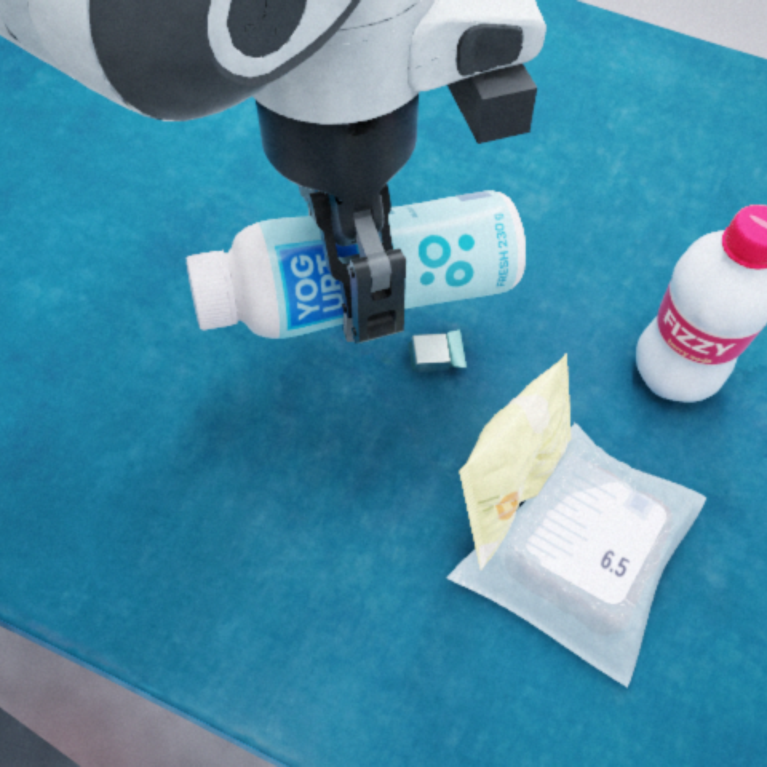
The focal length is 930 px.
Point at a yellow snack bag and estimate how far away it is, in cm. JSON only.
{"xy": [520, 446], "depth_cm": 49.1}
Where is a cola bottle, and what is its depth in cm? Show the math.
Position in the image: (735, 304)
Edges: (663, 298), (751, 342)
Apparent size = √((751 − 663)² + (342 − 298)²) = 98 px
True size ≈ 5.6 cm
Distance = focal length × true size / apparent size = 930 × 5.6 / 98 = 53.1 cm
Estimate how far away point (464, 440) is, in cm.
59.2
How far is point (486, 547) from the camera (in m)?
0.51
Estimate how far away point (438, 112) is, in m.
0.75
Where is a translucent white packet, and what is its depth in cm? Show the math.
Position in the image: (584, 542)
Edges: (539, 629), (636, 469)
Apparent size = √((636 − 539)² + (629 − 469)²) = 187 px
True size ≈ 10.9 cm
Distance = focal length × true size / apparent size = 930 × 10.9 / 187 = 54.2 cm
